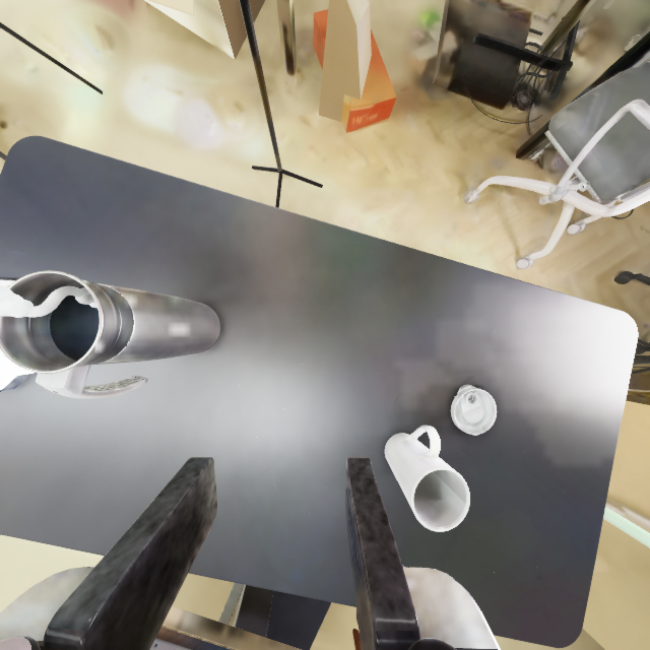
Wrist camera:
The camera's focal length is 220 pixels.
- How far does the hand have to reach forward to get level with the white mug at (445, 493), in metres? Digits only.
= 0.242
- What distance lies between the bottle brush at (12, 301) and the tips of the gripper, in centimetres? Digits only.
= 23.7
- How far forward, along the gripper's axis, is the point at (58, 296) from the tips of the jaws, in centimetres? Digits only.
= 12.5
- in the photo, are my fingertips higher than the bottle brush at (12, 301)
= Nope
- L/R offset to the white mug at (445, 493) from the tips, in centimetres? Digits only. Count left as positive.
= -20.1
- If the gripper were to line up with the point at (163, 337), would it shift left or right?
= left
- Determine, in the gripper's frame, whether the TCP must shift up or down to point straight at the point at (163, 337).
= up
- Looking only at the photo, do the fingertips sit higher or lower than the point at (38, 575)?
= Higher
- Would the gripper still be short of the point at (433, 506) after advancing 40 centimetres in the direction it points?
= Nope
